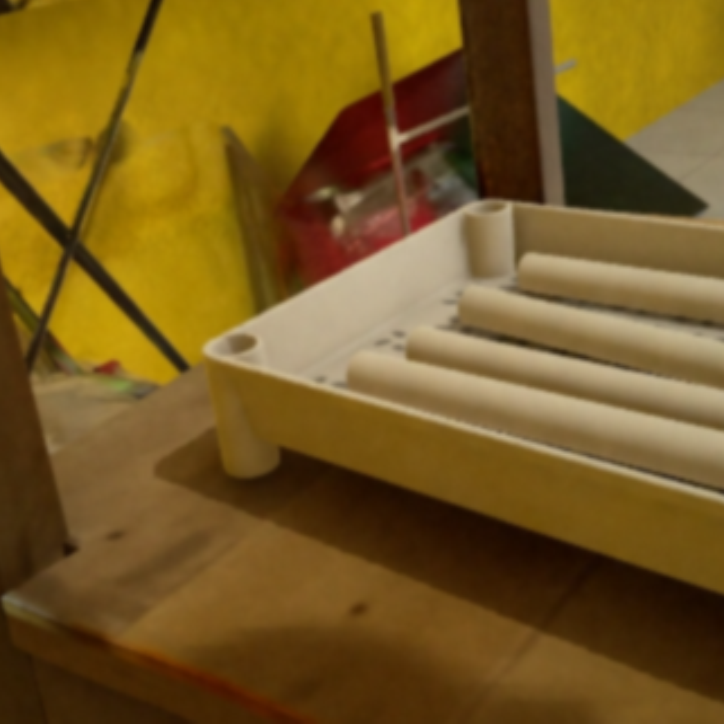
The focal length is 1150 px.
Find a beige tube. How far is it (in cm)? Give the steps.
Pixel: (720, 461)
Edges: (677, 478), (691, 424)
Span in pixels = sqrt((691 - 677)**2 + (478 - 424)**2) = 56 px
True span ~ 1.7 cm
Distance = focal length * true span / span in pixels = 1150 * 1.7 / 56 = 34.9 cm
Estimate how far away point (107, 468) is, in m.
0.46
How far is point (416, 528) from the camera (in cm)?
39.4
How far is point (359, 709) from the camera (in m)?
0.32
